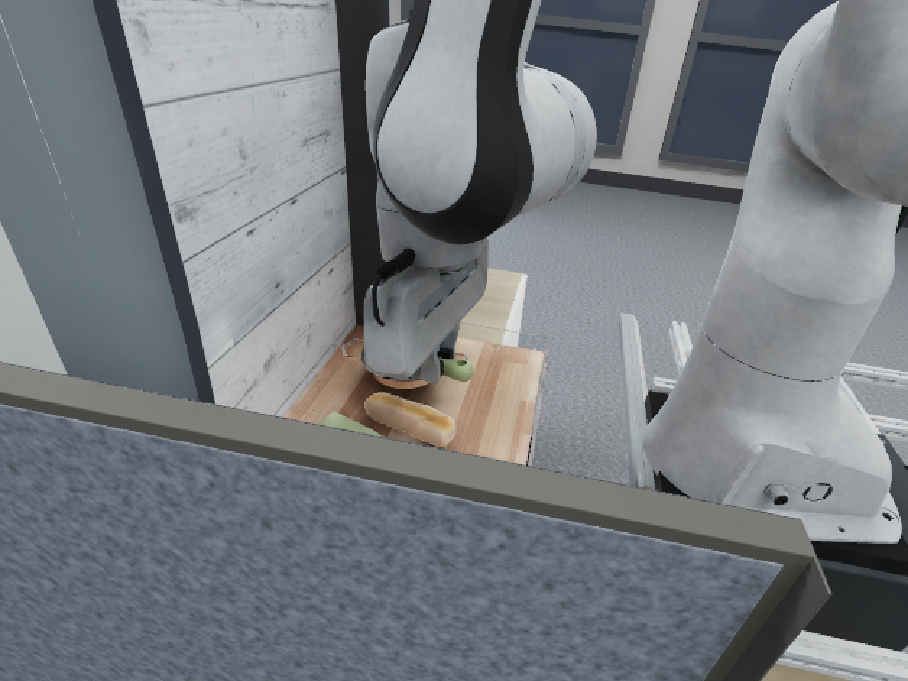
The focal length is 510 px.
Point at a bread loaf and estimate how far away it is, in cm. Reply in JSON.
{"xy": [378, 409], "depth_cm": 51.0}
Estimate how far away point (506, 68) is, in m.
0.25
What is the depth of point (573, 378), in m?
1.63
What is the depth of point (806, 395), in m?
0.39
